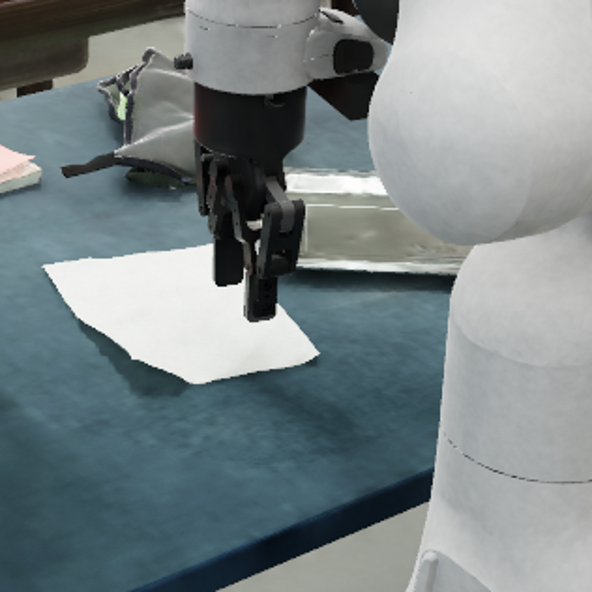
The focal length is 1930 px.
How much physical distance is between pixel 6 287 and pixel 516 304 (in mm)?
615

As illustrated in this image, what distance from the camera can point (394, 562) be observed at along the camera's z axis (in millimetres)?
2472

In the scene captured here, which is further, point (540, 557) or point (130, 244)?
point (130, 244)

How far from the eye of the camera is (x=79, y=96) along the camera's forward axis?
182.8 centimetres

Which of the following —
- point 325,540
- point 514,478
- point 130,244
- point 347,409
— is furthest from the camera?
point 130,244

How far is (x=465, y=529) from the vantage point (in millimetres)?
1012

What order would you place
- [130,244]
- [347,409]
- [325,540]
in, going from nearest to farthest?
[325,540]
[347,409]
[130,244]

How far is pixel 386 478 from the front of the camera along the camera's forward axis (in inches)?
49.68

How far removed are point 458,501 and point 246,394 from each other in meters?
0.358

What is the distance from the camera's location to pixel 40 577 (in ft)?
3.777

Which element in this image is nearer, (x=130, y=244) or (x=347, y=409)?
(x=347, y=409)

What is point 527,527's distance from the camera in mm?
989

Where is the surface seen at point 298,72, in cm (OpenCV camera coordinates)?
(0.2, -14.4, 123.7)

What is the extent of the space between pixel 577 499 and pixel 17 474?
416mm

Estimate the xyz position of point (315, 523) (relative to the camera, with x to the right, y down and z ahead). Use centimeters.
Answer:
(1.2, 14.3, 122.1)

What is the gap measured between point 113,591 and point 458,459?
9.89 inches

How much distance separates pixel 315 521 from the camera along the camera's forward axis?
1.220m

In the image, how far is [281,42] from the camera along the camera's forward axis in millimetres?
1219

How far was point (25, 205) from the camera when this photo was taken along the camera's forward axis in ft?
5.277

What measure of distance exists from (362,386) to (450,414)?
1.185 feet

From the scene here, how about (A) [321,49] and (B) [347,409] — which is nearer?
(A) [321,49]

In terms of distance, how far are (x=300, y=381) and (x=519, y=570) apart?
0.400 metres

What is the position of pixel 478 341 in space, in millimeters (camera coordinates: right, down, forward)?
(91, 23, 967)
